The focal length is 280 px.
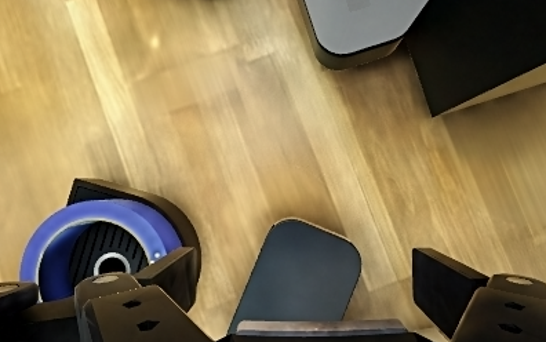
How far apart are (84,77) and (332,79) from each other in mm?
222

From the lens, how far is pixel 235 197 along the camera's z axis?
0.816 feet

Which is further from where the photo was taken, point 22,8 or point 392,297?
point 22,8

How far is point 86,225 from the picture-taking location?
0.22 metres

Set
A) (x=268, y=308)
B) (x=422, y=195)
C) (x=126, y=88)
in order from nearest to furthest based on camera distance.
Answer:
(x=268, y=308)
(x=422, y=195)
(x=126, y=88)

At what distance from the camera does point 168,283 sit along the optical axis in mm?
88

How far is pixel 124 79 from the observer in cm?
26.2

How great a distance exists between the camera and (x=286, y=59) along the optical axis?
250 mm

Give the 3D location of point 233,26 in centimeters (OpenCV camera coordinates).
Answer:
(-3.4, -12.9, 25.6)

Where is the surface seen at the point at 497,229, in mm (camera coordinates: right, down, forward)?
(193, 50, 228)

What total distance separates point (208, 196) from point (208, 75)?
0.354 ft

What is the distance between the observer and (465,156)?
0.764 feet

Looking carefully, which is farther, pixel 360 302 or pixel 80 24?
pixel 80 24

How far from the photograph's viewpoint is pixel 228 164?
25.1 cm

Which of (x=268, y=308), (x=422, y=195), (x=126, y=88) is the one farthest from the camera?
(x=126, y=88)

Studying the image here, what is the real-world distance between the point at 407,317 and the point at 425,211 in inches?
3.60

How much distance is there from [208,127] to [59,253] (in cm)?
14.3

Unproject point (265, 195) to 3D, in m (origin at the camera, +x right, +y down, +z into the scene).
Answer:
(-0.006, 0.021, 0.247)

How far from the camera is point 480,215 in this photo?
230 millimetres

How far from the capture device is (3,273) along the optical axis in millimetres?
264

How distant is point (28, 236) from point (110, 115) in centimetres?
12.8

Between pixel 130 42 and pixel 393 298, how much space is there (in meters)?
0.32
